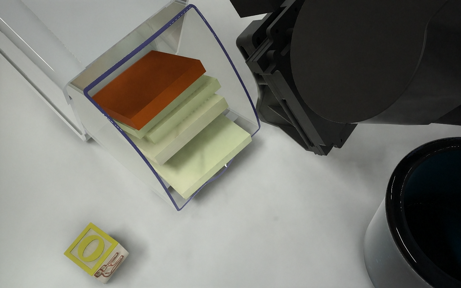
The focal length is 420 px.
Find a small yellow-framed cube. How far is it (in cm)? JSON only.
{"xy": [89, 246], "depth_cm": 31.2}
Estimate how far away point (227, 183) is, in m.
0.362
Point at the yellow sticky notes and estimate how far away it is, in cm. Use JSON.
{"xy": [167, 150], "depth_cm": 33.1}
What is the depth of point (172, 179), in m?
0.343
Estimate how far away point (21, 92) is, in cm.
43.0
